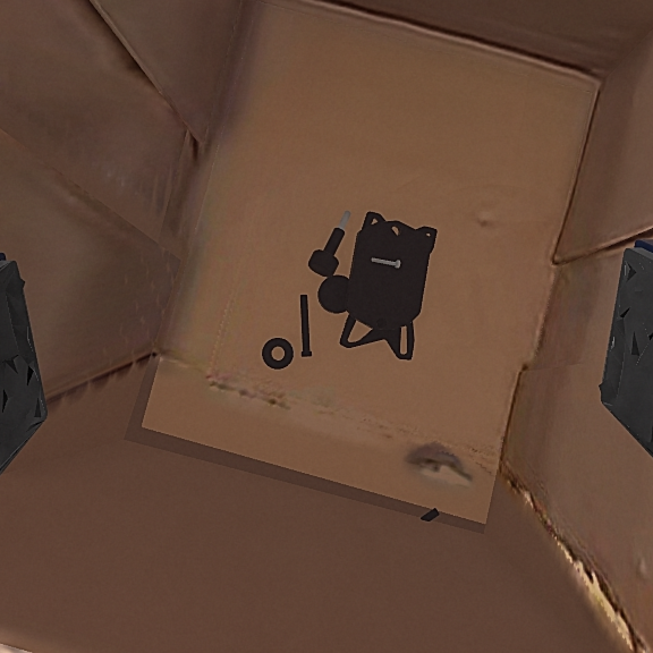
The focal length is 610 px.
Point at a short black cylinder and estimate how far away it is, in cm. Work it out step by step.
Location: (335, 298)
Endpoints: (330, 312), (334, 275)
Apparent size = √((334 - 330)² + (312 - 275)²) = 37 px
Physical size ≈ 2.7 cm
Depth = focal length · physical size / apparent size = 610 · 2.7 / 37 = 44.5 cm
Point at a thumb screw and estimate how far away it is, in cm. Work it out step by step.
Location: (325, 257)
Endpoints: (318, 274), (349, 212)
Apparent size = √((349 - 318)² + (274 - 212)²) = 69 px
Physical size ≈ 5.2 cm
Depth = focal length · physical size / apparent size = 610 · 5.2 / 69 = 46.0 cm
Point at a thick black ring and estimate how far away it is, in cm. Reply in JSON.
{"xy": [286, 361], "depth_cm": 43.9}
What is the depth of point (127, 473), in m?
0.351
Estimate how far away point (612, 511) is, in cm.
27.5
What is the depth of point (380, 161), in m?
0.456
